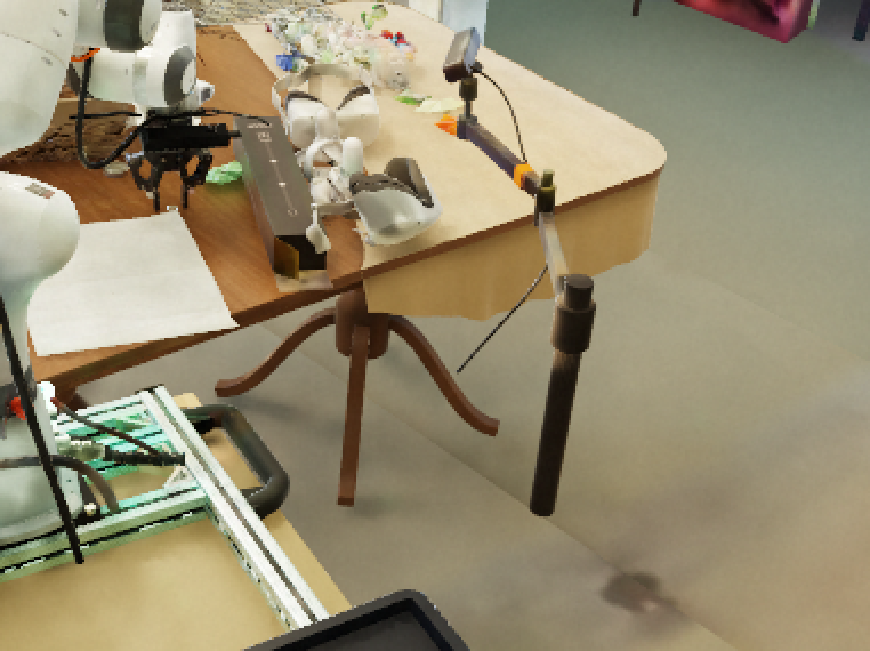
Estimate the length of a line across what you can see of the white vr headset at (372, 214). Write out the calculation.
Physical size ≈ 11.1 cm
Opposite edges: (367, 175), (377, 244)
Size in the image = sqrt((377 - 367)^2 + (244 - 175)^2) = 70 px
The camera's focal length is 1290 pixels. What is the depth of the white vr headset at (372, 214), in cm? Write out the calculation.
Depth = focal length * physical size / size in the image = 1290 * 11.1 / 70 = 204.6 cm
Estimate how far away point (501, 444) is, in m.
3.03
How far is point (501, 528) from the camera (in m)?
2.77
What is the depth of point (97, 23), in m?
1.51
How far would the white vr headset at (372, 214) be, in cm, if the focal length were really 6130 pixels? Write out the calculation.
Depth = focal length * physical size / size in the image = 6130 * 11.1 / 70 = 972.0 cm
